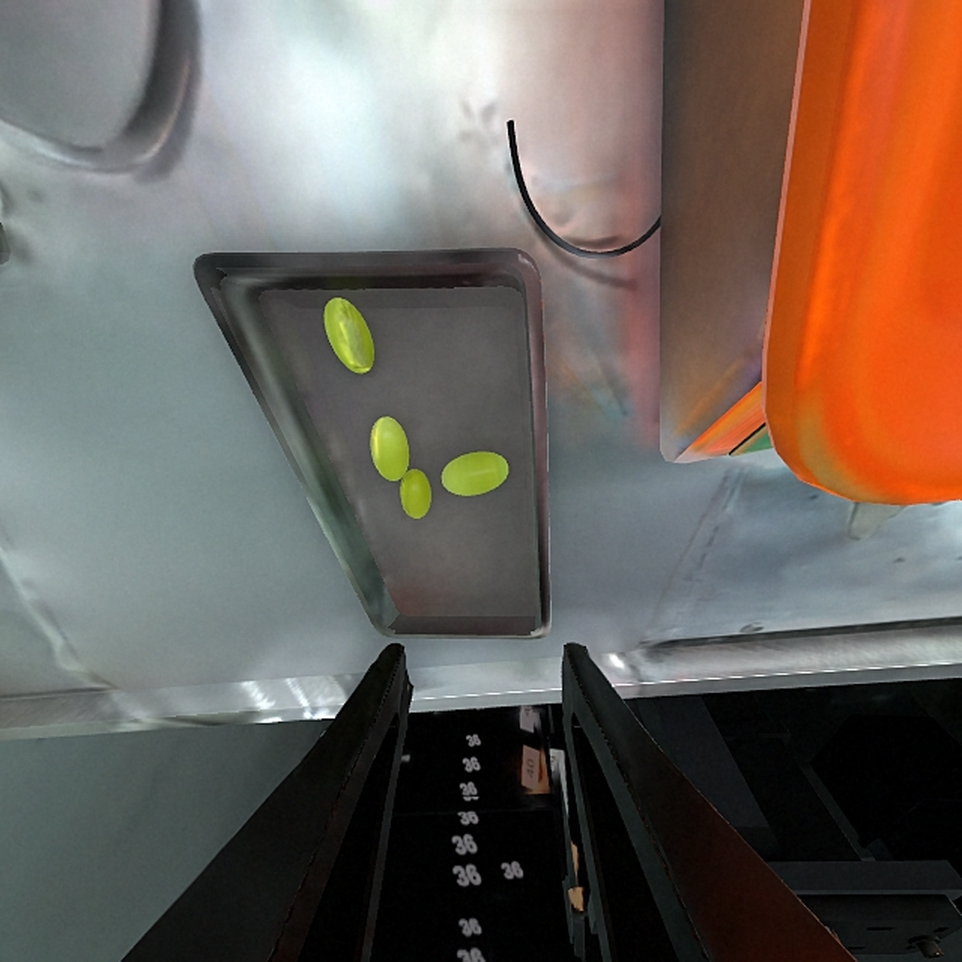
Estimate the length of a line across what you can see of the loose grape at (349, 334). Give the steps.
Physical span ~ 1.7 cm
Edge pixels: (330, 344), (368, 326)
Apparent span = sqrt((368 - 330)**2 + (344 - 326)**2) = 42 px
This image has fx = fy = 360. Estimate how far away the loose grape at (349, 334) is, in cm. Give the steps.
Distance from the camera = focal length * physical span / apparent span = 360 * 1.7 / 42 = 14.6 cm
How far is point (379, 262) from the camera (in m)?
0.120
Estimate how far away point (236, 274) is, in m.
0.125
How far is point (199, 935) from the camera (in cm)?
3.7
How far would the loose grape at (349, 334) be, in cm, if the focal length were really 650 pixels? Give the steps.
Distance from the camera = focal length * physical span / apparent span = 650 * 1.7 / 42 = 26.3 cm
